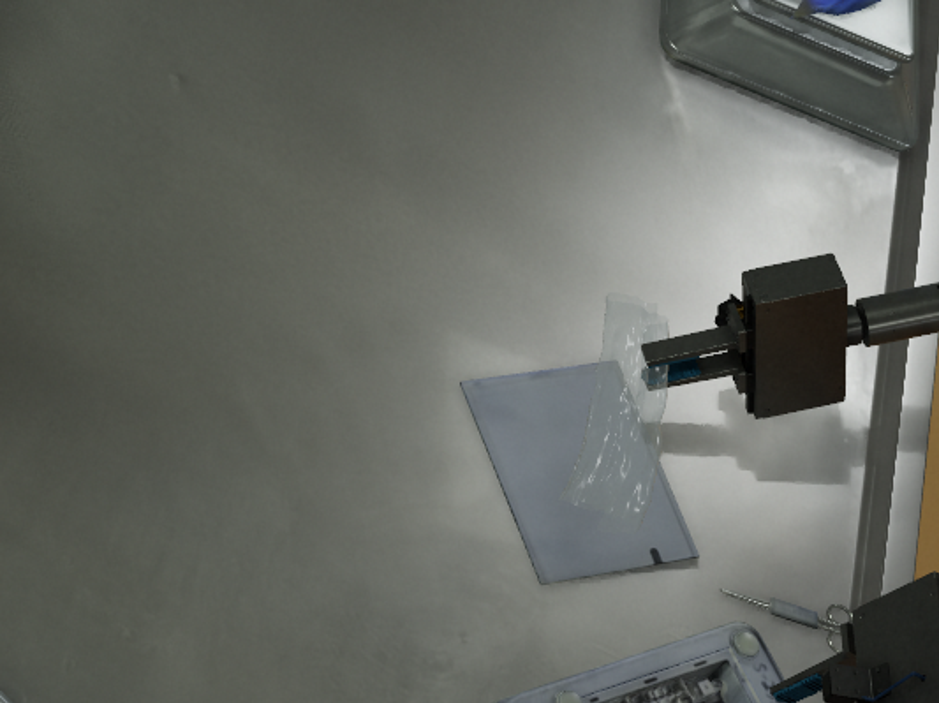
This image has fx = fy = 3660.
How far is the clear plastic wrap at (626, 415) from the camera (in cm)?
326.4
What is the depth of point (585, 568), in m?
3.175
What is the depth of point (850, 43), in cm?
356.2
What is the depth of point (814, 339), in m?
3.183
